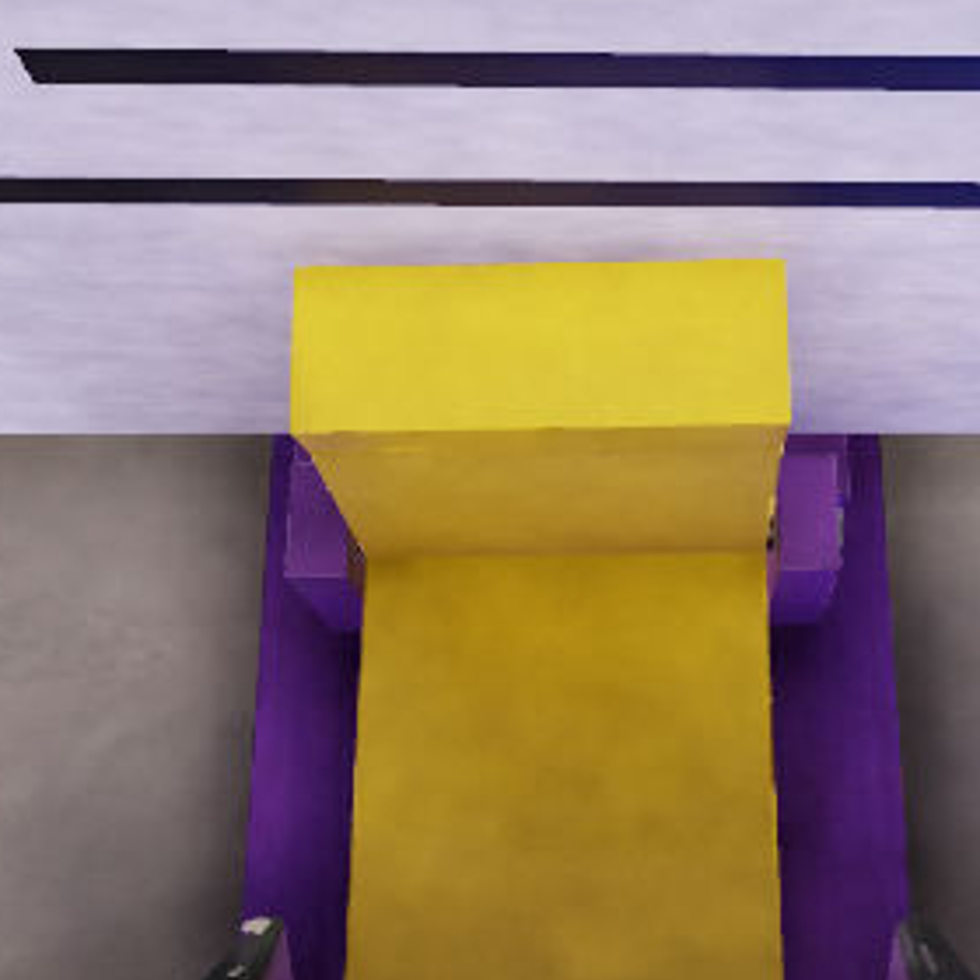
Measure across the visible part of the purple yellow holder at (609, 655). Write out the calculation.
Actual size ≈ 7.0 cm
Endpoints: (259, 661), (892, 651)
Size in pixels = √((892 − 259)² + (661 − 651)²) = 633 px
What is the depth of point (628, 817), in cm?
14.3
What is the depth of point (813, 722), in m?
0.165
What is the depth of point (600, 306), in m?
0.123
